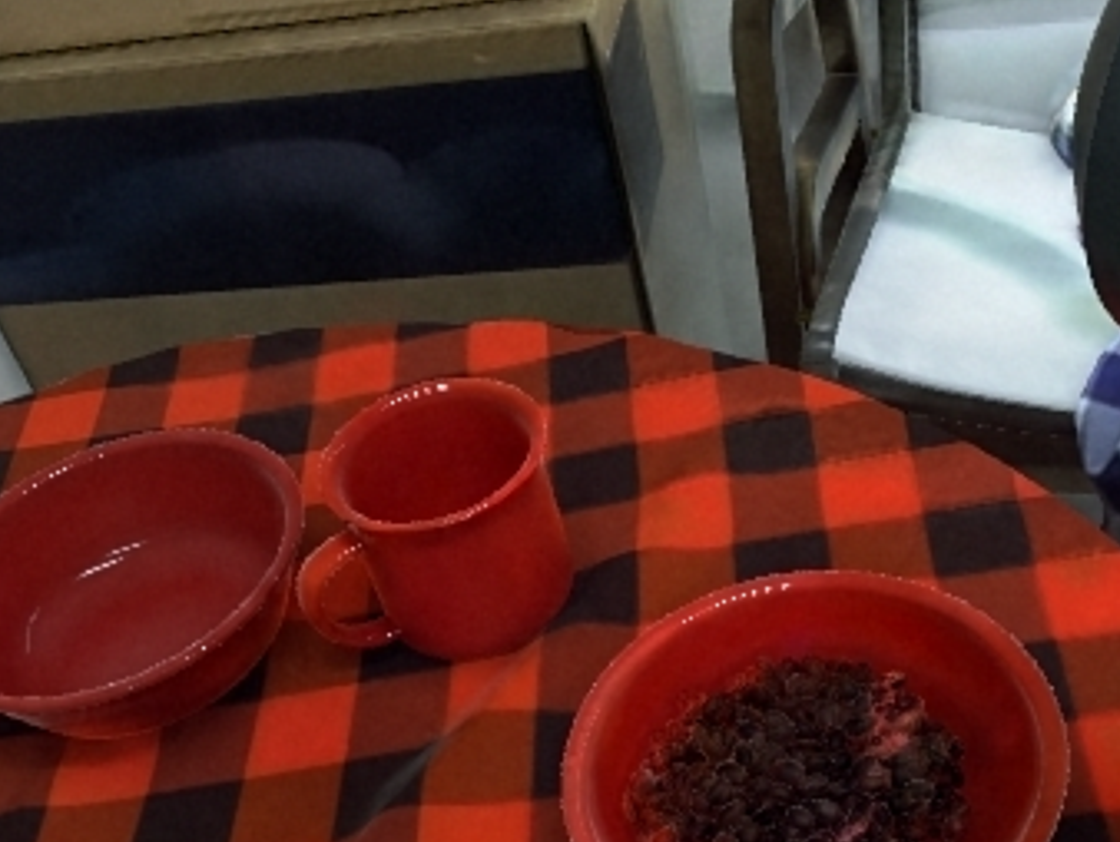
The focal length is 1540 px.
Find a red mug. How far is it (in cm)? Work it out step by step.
Location: (462, 488)
Edges: (435, 382), (435, 655)
Apparent size = 655 - 382 = 273 px
Real size ≈ 11.2 cm
Depth = focal length * real size / apparent size = 1540 * 11.2 / 273 = 63.2 cm
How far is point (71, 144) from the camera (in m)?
1.155
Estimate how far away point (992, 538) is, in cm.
62.8
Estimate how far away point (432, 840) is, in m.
0.559
